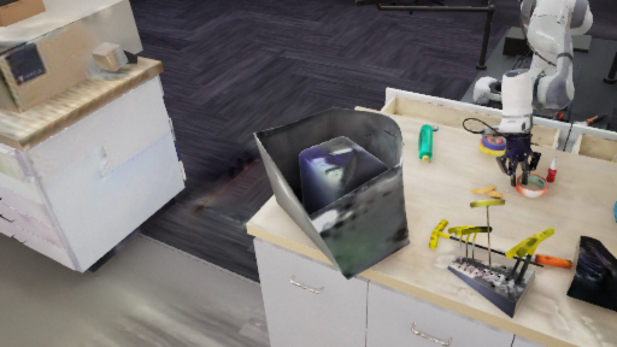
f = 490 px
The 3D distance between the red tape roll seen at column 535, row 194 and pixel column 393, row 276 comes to 2 feet.
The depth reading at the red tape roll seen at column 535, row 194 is 5 feet.
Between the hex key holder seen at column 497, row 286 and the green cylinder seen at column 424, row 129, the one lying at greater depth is the green cylinder.
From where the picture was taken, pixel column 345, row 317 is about 5 feet away.
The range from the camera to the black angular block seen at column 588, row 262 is 4 feet.
